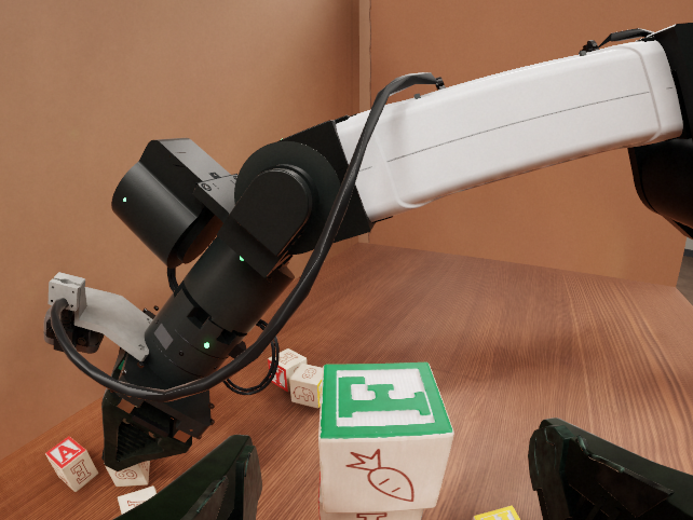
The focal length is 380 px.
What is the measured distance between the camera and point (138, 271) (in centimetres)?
38.7

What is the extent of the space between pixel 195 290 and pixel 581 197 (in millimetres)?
772

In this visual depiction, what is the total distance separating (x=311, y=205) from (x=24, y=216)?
28.1 cm

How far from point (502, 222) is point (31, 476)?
2.913 ft

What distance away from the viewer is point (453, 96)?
0.167 m

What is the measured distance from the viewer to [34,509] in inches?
7.43

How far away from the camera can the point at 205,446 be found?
0.299m

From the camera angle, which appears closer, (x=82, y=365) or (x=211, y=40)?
(x=82, y=365)

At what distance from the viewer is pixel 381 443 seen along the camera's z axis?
0.076 m

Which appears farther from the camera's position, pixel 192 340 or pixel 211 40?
pixel 211 40

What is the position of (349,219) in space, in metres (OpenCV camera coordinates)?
(0.001, -0.020, 0.184)

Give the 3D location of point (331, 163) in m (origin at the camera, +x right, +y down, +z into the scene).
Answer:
(-0.007, -0.046, 0.177)

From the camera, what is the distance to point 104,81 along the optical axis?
0.303 m

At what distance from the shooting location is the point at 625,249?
0.678 metres

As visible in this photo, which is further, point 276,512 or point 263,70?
point 263,70

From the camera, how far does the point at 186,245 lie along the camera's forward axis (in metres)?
0.225

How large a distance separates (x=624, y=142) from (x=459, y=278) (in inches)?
22.30

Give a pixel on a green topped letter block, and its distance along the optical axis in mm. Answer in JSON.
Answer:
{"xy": [368, 450], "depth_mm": 76}
